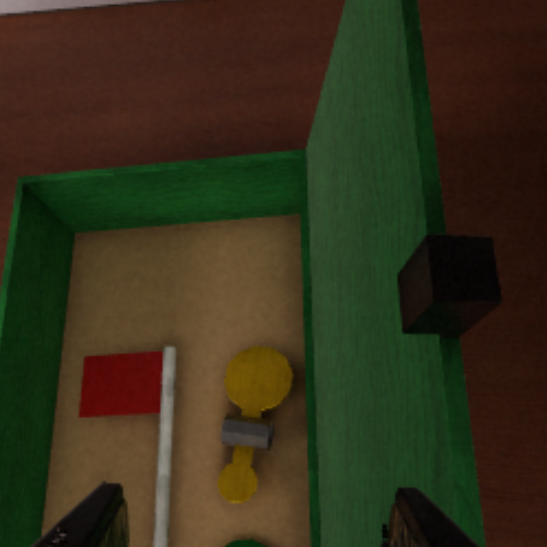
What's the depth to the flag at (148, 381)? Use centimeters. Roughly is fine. 45 centimeters
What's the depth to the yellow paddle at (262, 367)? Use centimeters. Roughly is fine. 44 centimeters
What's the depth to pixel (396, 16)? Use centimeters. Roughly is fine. 21 centimeters
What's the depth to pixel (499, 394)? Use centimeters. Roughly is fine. 42 centimeters
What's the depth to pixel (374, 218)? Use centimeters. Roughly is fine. 23 centimeters
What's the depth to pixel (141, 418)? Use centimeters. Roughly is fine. 44 centimeters
